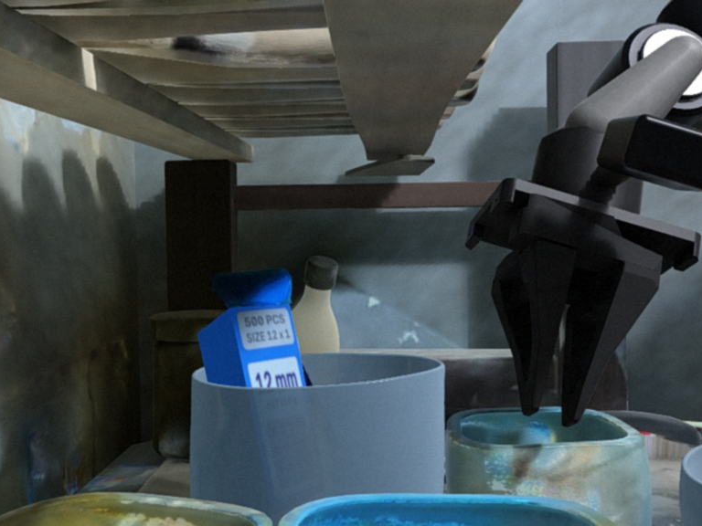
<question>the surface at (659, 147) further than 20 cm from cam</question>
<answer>yes</answer>
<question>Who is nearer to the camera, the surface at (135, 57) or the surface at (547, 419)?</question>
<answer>The surface at (135, 57), it seems.</answer>
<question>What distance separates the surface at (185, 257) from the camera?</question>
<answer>83.8 cm from the camera.</answer>
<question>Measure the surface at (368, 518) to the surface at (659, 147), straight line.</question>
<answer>I get 18.8 cm.</answer>
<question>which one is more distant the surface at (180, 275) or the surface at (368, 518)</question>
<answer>The surface at (180, 275) is further.</answer>
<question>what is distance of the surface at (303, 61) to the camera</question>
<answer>42.7 cm from the camera.</answer>
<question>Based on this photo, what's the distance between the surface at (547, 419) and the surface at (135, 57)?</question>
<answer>Somewhere around 31.8 cm.</answer>
